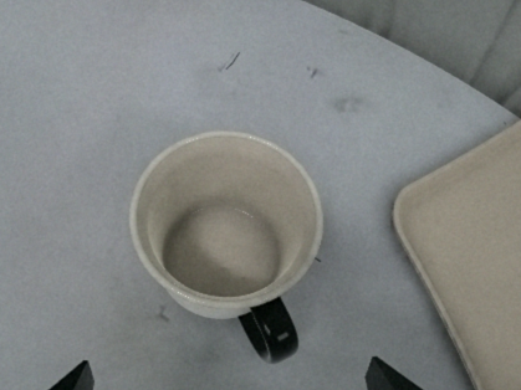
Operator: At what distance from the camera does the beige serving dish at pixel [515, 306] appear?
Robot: 0.178 meters.
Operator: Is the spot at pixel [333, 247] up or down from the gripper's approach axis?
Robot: Down.
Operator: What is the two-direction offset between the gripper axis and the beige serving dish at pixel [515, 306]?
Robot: 0.205 meters to the right / 0.062 meters down.
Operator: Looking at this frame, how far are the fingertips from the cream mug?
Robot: 0.122 meters.
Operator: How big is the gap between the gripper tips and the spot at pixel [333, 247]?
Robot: 0.137 meters.
